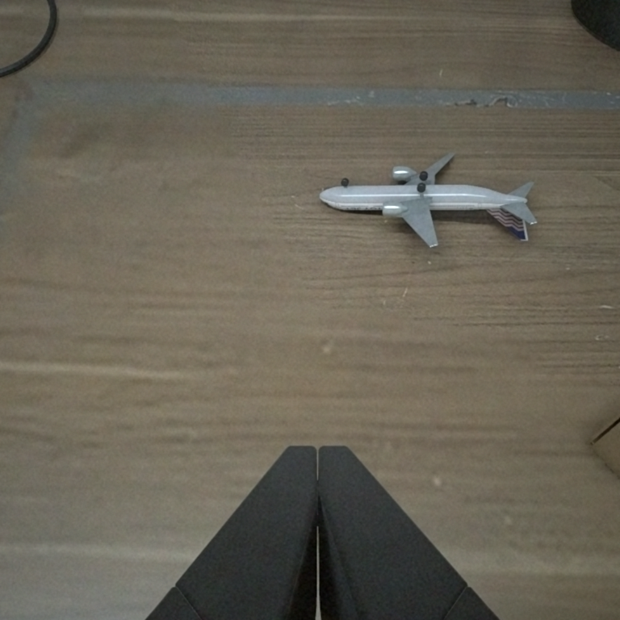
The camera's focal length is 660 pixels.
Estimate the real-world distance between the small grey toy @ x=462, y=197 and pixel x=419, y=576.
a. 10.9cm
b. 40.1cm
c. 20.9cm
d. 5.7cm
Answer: b
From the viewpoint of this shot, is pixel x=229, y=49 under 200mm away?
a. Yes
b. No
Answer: b
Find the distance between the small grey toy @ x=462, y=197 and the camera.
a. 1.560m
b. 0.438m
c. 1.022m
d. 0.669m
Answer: b
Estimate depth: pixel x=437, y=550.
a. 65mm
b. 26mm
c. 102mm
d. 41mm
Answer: a
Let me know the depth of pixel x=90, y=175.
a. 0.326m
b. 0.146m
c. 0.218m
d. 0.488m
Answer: d
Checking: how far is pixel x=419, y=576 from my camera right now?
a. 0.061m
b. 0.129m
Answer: a
